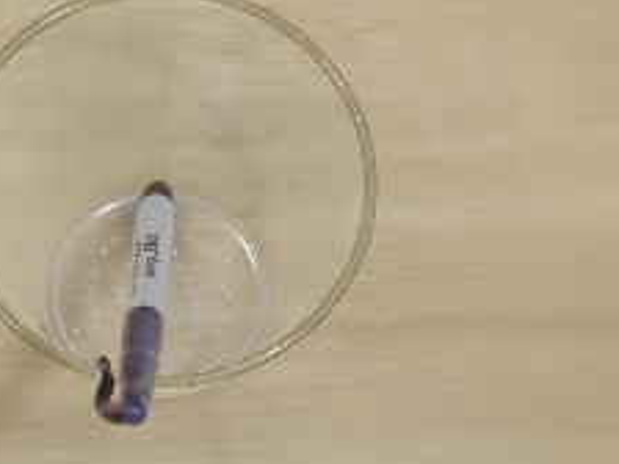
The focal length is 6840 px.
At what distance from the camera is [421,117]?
63.76 inches

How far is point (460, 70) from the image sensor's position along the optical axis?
1.624m

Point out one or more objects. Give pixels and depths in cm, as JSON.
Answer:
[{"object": "purple capped pen", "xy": [150, 305], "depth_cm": 152.1}]

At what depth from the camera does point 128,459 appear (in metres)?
1.588

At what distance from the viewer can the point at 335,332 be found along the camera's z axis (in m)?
1.600

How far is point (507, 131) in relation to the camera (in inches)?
63.73

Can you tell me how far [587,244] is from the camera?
1.609 metres

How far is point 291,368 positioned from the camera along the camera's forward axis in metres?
1.596

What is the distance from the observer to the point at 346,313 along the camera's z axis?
160.2cm
